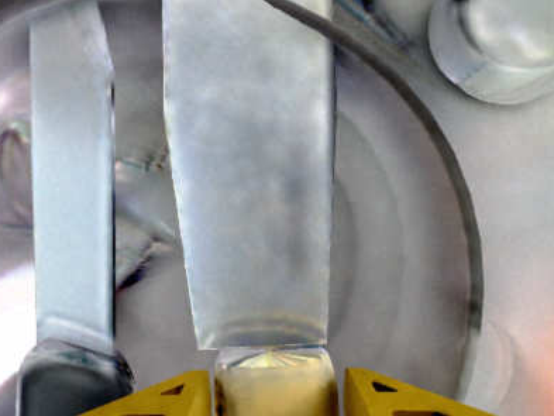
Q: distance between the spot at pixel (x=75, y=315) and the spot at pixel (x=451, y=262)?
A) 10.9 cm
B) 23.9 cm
A)
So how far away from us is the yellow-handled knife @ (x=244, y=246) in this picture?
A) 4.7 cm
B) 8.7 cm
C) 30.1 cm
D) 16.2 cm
B)
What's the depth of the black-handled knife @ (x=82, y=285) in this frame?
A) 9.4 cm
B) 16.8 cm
A)
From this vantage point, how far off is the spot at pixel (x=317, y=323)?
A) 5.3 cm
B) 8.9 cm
B)
